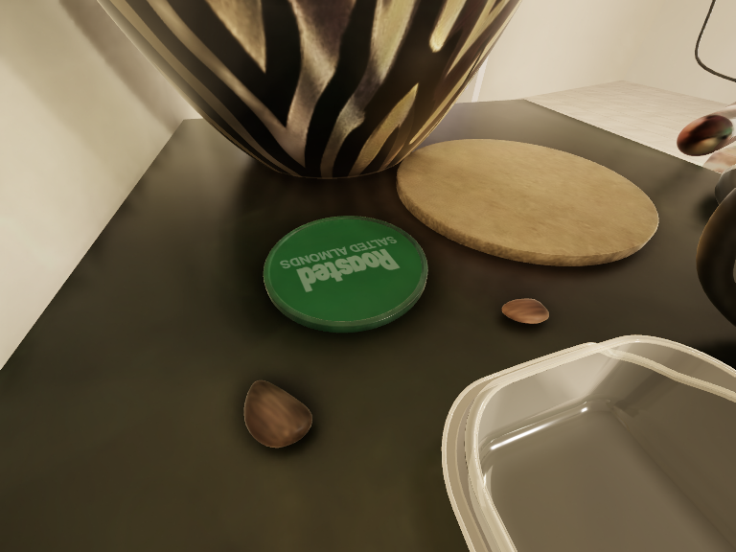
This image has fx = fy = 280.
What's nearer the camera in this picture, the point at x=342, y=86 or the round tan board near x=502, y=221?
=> The point at x=342, y=86
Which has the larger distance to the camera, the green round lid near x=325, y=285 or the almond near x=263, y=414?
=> The green round lid
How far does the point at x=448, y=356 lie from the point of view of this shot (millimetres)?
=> About 119 millimeters
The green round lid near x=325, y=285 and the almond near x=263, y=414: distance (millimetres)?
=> About 65 millimeters
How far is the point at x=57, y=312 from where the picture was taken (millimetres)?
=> About 133 millimeters
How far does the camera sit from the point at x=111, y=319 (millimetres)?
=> About 130 millimeters
